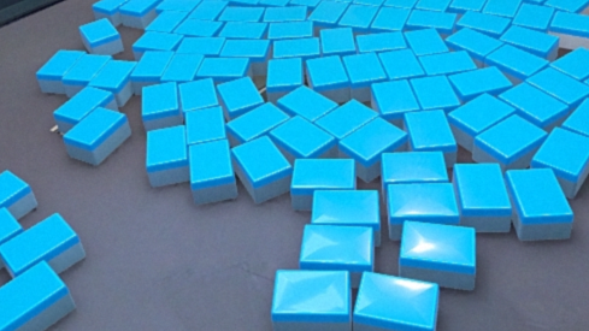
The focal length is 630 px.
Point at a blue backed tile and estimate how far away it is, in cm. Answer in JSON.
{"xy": [15, 314], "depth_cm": 42.8}
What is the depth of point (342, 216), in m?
0.47
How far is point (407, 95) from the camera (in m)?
0.59
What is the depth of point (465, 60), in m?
0.63
